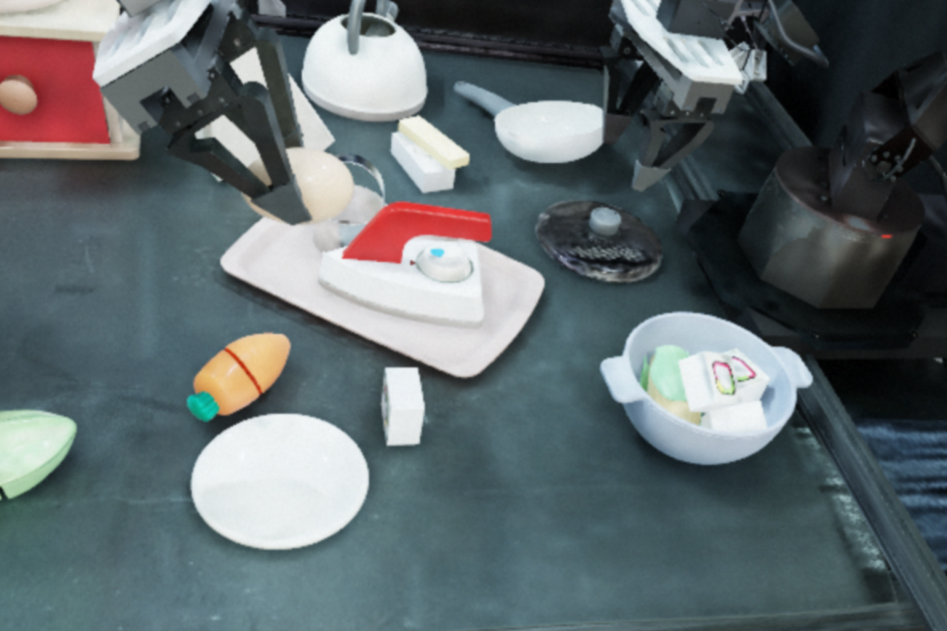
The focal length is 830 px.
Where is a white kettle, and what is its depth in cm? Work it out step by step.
Location: (363, 72)
Endpoints: (302, 73), (407, 32)
Span in the image = √((407 - 302)² + (73 - 32)²) = 113 px
Actual span ≈ 11.0 cm
Depth = focal length · actual span / span in the image = 830 · 11.0 / 113 = 80.8 cm
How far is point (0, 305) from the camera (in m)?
0.552
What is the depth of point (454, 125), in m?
0.838
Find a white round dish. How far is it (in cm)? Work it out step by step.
Location: (318, 480)
Endpoints: (192, 481), (368, 481)
Span in the image = 368 - 192 = 176 px
Actual span ≈ 9.9 cm
Depth = focal length · actual span / span in the image = 830 · 9.9 / 176 = 46.7 cm
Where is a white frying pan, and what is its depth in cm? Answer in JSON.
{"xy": [550, 120], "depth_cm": 85.5}
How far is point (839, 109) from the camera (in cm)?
94.9
